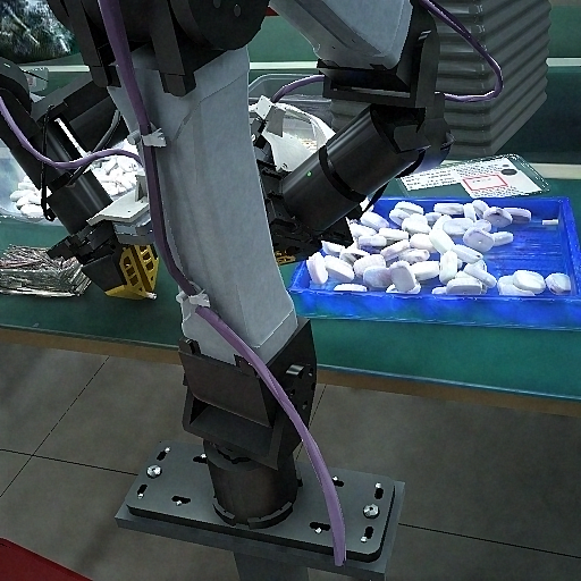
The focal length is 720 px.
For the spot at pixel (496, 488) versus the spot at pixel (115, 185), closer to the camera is the spot at pixel (115, 185).
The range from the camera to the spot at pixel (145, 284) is 782 mm.
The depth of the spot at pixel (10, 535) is 1489 mm.
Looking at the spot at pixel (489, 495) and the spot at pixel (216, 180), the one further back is the spot at pixel (489, 495).
